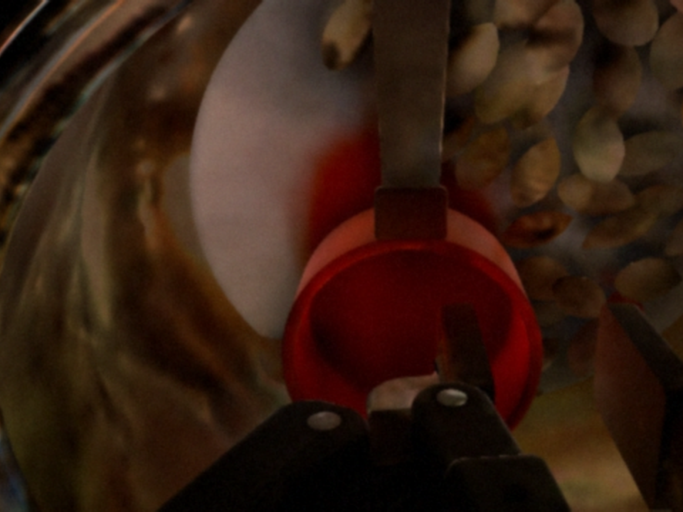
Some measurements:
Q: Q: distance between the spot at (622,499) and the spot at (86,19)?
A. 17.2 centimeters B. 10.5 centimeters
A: A
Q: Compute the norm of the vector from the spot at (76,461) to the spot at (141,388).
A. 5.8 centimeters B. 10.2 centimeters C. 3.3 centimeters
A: C
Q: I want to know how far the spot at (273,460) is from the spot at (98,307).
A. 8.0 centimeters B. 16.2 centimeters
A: A
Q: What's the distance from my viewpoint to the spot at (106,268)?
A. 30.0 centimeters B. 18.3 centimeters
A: B
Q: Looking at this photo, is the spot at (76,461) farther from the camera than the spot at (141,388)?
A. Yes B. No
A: B
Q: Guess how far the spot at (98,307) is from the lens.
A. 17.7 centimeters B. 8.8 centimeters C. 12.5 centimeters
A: A
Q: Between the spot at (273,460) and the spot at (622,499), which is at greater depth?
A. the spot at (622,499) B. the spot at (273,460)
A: A
